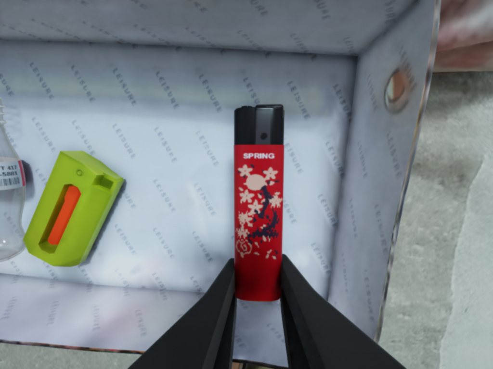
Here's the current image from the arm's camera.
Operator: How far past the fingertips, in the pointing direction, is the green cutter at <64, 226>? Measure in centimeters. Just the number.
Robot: 3.1
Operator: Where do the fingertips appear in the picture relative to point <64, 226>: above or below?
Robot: below
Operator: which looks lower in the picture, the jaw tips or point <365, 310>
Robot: point <365, 310>
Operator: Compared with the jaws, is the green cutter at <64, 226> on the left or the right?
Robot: left
